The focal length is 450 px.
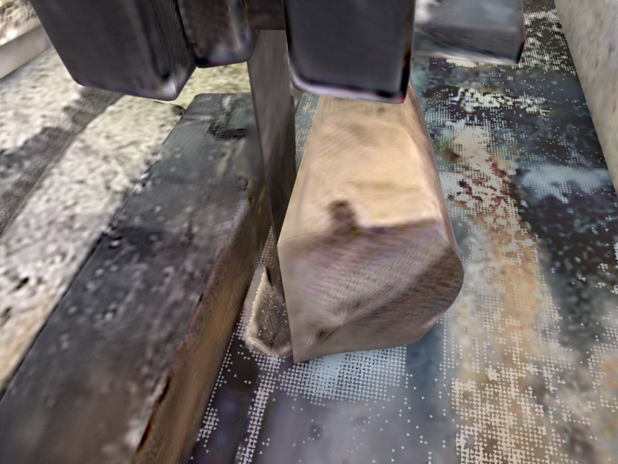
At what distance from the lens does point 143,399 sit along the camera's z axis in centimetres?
19.1

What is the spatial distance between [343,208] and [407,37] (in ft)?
0.244

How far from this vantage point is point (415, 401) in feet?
0.770

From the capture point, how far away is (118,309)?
221 millimetres

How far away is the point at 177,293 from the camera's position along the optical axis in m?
0.224

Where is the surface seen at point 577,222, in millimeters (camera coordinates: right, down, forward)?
(184, -7, 308)

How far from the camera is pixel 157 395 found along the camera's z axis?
19.2cm

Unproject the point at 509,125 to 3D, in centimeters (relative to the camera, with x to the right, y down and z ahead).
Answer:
(16.8, -9.0, 37.7)

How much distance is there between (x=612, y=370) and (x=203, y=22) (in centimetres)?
26.2

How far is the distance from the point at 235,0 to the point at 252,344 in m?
0.183

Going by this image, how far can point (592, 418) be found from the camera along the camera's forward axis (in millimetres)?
226

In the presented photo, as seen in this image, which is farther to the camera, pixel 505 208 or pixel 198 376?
pixel 505 208

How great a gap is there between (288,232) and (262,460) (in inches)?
4.80

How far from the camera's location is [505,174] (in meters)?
0.340

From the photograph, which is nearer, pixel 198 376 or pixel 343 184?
pixel 343 184

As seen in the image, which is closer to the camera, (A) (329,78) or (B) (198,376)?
(A) (329,78)

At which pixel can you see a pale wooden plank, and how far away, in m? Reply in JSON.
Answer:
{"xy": [340, 229], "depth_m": 0.171}

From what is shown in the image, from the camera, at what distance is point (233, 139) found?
297 mm
